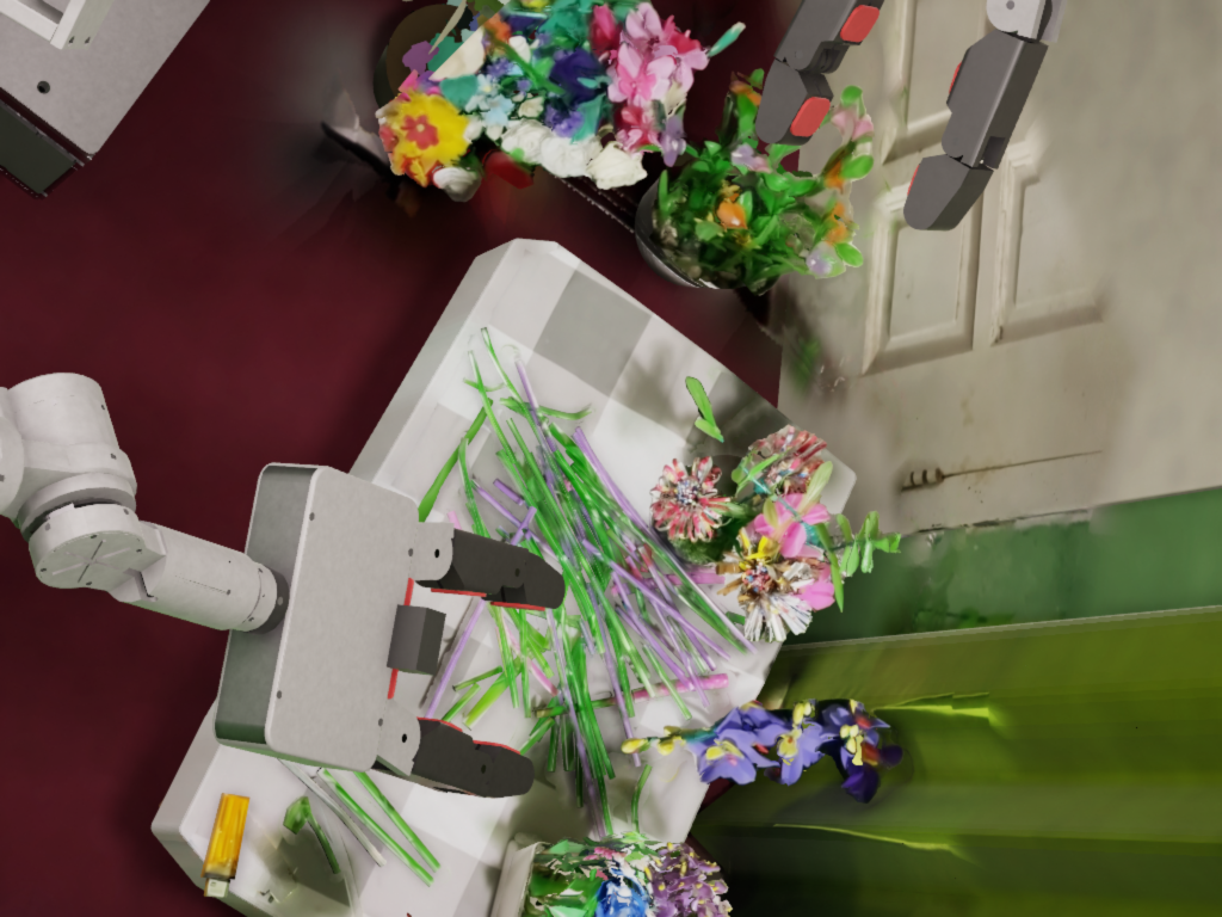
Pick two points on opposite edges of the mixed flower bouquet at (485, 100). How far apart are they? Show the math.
Actual size ≈ 29.2 cm
Edge pixels: (376, 100), (686, 100)
Size in the image = 686 - 376 = 310 px
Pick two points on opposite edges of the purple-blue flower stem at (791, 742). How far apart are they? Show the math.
Actual size ≈ 20.1 cm
Edge pixels: (663, 727), (903, 756)
Size in the image = √((903 - 663)² + (756 - 727)²) = 242 px
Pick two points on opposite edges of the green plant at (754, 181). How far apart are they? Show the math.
Actual size ≈ 17.6 cm
Edge pixels: (663, 169), (849, 194)
Size in the image = √((849 - 663)² + (194 - 169)²) = 188 px
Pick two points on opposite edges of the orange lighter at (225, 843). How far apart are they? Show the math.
Actual size ≈ 8.2 cm
Edge pixels: (212, 896), (238, 795)
Size in the image = √((238 - 212)² + (896 - 795)²) = 104 px
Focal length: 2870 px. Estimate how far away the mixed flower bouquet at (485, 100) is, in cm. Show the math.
Depth = focal length · actual size / size in the image = 2870 · 29.2 / 310 = 270.3 cm
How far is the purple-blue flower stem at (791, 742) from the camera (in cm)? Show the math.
Depth = focal length · actual size / size in the image = 2870 · 20.1 / 242 = 238.4 cm
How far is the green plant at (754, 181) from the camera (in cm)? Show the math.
Depth = focal length · actual size / size in the image = 2870 · 17.6 / 188 = 268.7 cm
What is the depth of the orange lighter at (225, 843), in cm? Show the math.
Depth = focal length · actual size / size in the image = 2870 · 8.2 / 104 = 226.3 cm
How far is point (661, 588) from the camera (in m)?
2.439
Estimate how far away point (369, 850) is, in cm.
232.4
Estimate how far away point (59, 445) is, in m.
1.593
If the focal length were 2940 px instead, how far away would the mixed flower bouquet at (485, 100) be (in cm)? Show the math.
Depth = focal length · actual size / size in the image = 2940 · 29.2 / 310 = 276.9 cm
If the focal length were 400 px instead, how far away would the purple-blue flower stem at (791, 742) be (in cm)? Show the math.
Depth = focal length · actual size / size in the image = 400 · 20.1 / 242 = 33.2 cm
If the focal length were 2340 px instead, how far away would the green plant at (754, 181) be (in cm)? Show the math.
Depth = focal length · actual size / size in the image = 2340 · 17.6 / 188 = 219.1 cm
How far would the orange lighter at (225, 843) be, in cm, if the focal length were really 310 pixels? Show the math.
Depth = focal length · actual size / size in the image = 310 · 8.2 / 104 = 24.4 cm
